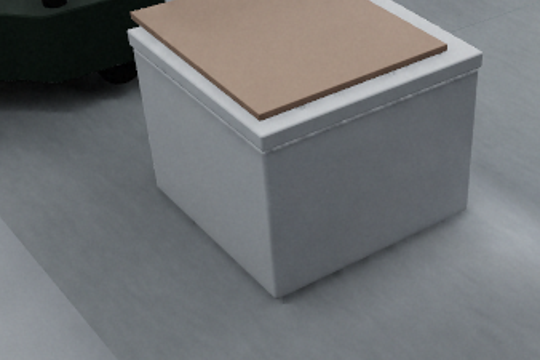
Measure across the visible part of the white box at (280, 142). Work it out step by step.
Real size ≈ 85.1 cm
Edge pixels: (156, 177), (477, 87)
Apparent size = √((477 - 156)² + (177 - 87)²) = 333 px
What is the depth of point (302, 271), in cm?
228.8
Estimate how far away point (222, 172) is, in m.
2.22
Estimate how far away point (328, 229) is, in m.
2.27
